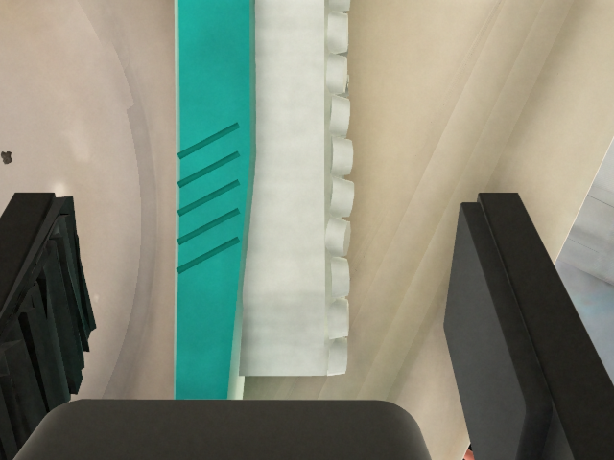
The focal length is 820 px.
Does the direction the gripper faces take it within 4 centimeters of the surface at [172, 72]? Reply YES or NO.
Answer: YES.
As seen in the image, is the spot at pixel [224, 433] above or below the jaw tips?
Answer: Below.
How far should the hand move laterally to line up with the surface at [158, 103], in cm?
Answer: Left: 3.7 centimeters.
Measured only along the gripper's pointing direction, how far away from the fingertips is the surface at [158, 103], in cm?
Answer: 12.2 centimeters.
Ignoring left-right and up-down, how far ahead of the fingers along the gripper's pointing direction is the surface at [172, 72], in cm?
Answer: 7.8 centimeters.
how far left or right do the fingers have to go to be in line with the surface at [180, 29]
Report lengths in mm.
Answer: Left: 13 millimeters.
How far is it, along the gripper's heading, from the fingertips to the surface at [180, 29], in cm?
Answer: 1.1 centimeters.
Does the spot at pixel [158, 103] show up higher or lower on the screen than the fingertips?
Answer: Higher.
